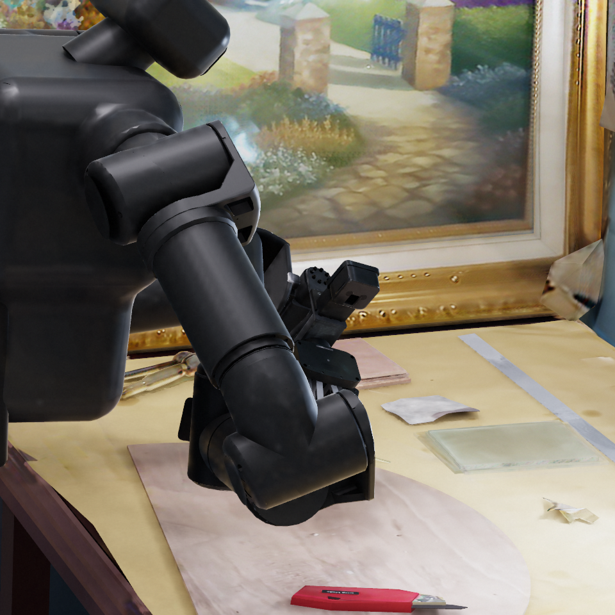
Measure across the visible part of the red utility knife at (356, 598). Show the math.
True span ≈ 16.2 cm
Opposite edges: (292, 596), (445, 603)
Apparent span = √((445 - 292)² + (603 - 596)²) = 153 px
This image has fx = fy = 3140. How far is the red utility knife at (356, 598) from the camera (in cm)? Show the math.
Depth = focal length · true span / apparent span = 3140 · 16.2 / 153 = 332.5 cm
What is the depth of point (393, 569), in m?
3.413
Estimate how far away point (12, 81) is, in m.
3.036
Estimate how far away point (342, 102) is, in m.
4.052
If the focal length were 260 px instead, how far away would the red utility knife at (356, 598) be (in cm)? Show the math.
Depth = focal length · true span / apparent span = 260 · 16.2 / 153 = 27.5 cm
